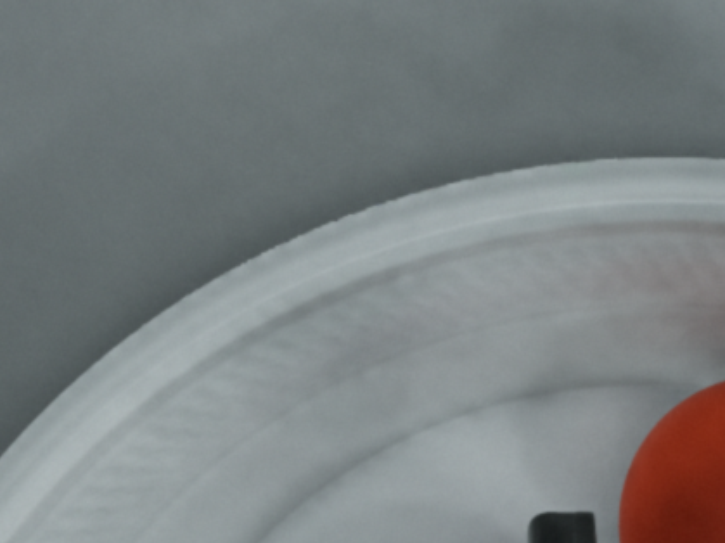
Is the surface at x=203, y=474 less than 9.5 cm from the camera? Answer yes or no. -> No.
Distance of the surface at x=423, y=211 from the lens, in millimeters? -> 183 mm from the camera.
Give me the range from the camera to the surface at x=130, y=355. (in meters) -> I'd estimate 0.191 m.
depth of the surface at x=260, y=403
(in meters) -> Looks like 0.197 m.
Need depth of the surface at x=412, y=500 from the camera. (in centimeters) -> Approximately 21.6 cm.
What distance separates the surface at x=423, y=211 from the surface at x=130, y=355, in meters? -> I'd say 0.042 m.
